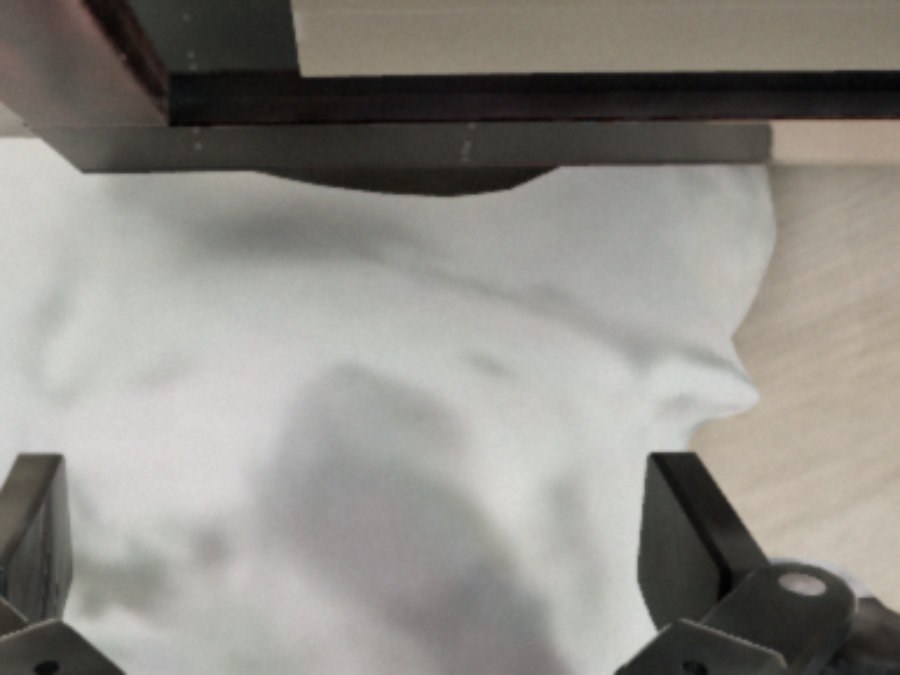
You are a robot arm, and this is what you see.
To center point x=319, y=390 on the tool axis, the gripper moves 0.006 meters to the left and 0.014 meters up.
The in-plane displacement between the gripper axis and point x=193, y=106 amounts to 0.026 meters to the left and 0.057 meters up.
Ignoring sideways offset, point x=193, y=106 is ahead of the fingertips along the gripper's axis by 0.017 meters.
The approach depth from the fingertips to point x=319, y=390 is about 0.005 meters.
